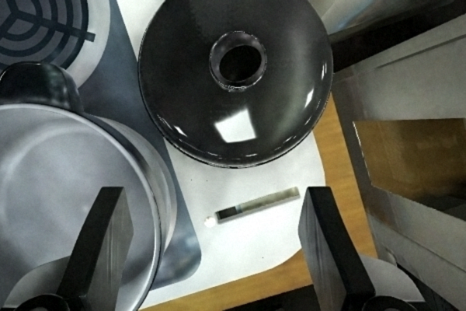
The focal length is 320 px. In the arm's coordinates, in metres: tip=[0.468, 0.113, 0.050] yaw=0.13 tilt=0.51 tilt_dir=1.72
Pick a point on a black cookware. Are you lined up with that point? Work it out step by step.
Black cookware: pixel (247, 57)
Where the gripper would land: (219, 167)
Offset right in the image: about 0.015 m
Offset up in the image: about 0.060 m
Image right, in the arm's axes = (cos(yaw), sin(yaw)) = (cos(0.13), sin(0.13)) = (0.992, 0.130)
Image up, in the arm's axes = (-sin(yaw), cos(yaw)) = (-0.130, 0.992)
Move = offset right * image right + offset up * image up = 0.015 * (0.992, 0.130) + 0.060 * (-0.130, 0.992) = (0.007, 0.061) m
Goal = tip + move = (0.468, 0.113) + (0.007, 0.061) = (0.475, 0.174) m
Length of the move = sqrt(0.007^2 + 0.061^2) = 0.061 m
Lined up (within 0.02 m)? 0.061 >= 0.02, so no
